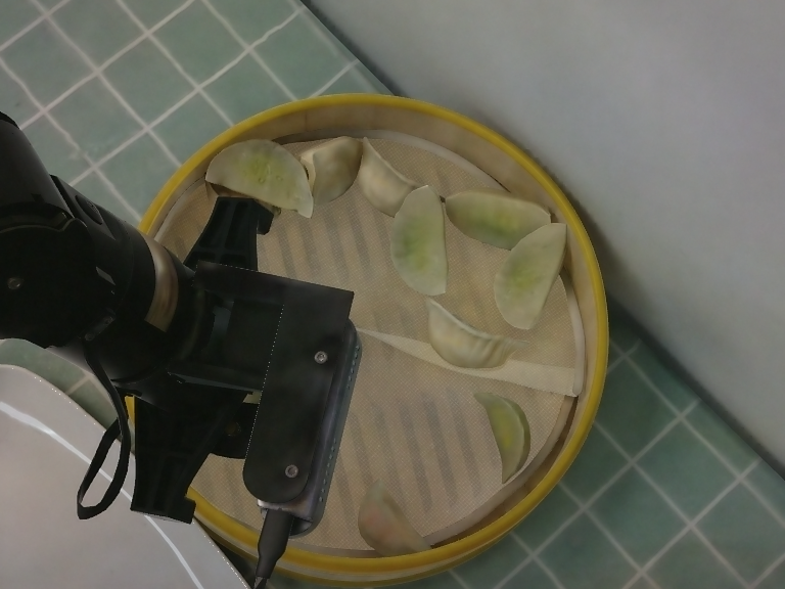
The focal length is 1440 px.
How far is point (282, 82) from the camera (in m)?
0.856
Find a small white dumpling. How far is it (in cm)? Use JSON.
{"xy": [336, 155], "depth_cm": 78.9}
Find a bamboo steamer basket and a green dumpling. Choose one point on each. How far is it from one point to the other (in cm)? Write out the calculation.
Bamboo steamer basket: at (375, 573), depth ≈ 71.3 cm
Green dumpling: at (510, 416), depth ≈ 75.9 cm
Difference in the image plane ≈ 10.2 cm
Depth difference = 75.9 − 71.3 = 4.6 cm
Total distance = √(difference in the image plane² + depth difference²) = √(10.2² + 4.6²) = 11.2 cm
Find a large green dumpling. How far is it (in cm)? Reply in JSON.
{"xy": [280, 168], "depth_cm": 77.9}
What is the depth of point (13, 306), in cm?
48.7
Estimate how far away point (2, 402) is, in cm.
77.2
